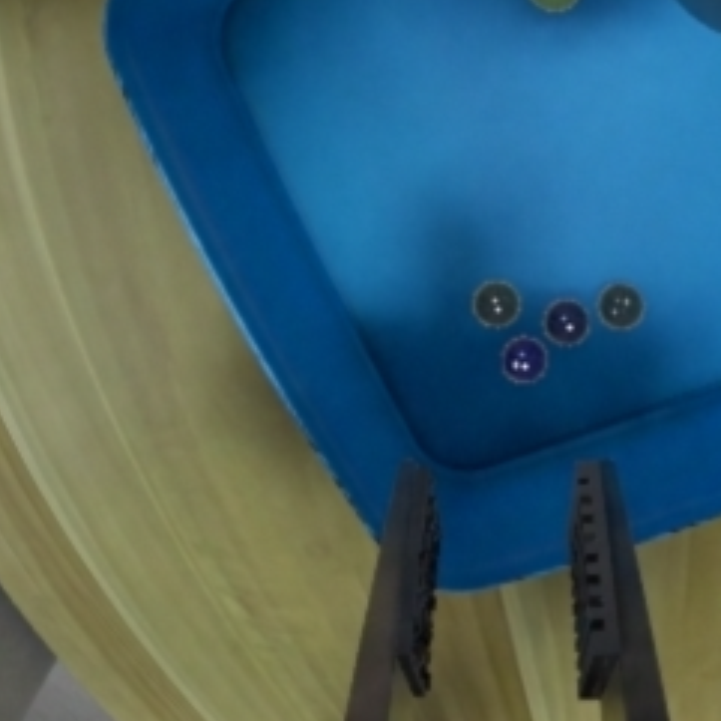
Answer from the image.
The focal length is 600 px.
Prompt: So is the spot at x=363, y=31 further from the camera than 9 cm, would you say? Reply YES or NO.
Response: YES

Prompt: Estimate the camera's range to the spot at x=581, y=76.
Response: 15.1 cm

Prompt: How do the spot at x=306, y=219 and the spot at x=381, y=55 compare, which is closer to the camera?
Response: the spot at x=381, y=55

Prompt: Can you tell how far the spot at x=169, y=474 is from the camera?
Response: 25.2 cm

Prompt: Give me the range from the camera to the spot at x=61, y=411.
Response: 25.1 cm

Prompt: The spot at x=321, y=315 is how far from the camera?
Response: 18.1 cm

